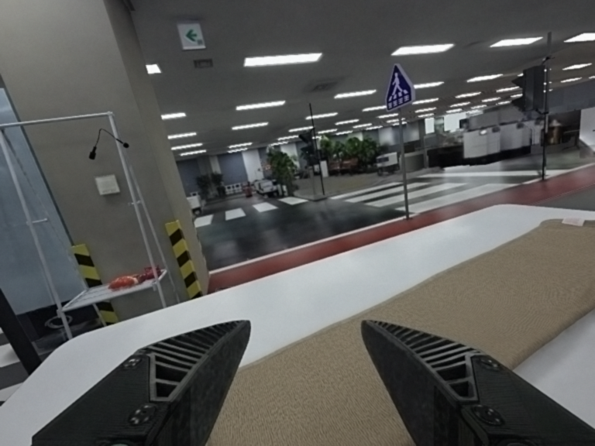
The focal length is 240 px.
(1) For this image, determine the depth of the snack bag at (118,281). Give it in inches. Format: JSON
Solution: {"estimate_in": 61.8}
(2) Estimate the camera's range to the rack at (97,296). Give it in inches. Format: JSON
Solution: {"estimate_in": 60.8}
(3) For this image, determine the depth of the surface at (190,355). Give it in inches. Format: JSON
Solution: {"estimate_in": 3.2}
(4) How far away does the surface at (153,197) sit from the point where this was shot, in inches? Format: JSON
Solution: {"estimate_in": 70.6}
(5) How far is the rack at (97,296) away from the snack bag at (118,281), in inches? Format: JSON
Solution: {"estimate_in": 6.1}
